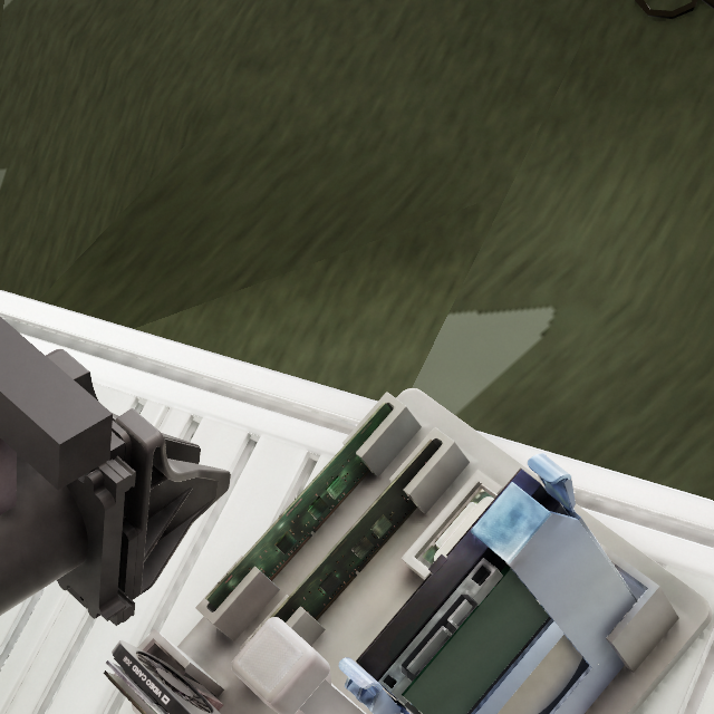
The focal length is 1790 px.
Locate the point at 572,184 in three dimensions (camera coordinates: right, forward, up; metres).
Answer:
(0.243, 2.006, 0.194)

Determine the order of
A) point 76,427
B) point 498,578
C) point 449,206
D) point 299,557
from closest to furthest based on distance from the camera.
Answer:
point 76,427 < point 498,578 < point 299,557 < point 449,206

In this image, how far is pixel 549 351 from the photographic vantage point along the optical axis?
1.913 m

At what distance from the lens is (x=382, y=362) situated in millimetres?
1988

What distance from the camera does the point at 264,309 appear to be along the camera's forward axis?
2.085 metres

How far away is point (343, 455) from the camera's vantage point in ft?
2.962

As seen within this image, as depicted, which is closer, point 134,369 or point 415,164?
point 134,369

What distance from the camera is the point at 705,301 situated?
187.1 cm

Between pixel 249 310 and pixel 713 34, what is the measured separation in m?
0.621

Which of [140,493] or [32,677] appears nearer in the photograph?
[140,493]

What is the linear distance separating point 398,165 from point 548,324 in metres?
0.308

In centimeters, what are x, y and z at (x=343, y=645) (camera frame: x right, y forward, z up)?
(-0.7, 88.1, -14.2)

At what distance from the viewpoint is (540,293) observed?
1952 mm

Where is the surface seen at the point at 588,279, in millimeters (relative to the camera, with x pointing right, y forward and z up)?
(251, 1938, 84)

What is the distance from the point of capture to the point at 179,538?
80.9 centimetres

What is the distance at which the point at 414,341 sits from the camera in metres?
1.984

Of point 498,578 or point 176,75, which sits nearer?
point 498,578

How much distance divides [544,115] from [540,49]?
0.098m

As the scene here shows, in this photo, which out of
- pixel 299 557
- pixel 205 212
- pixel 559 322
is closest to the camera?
pixel 299 557

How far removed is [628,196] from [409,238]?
0.257 meters

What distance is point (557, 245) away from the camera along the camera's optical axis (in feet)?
6.478

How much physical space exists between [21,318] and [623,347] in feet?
3.082

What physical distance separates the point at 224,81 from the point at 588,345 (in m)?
0.663
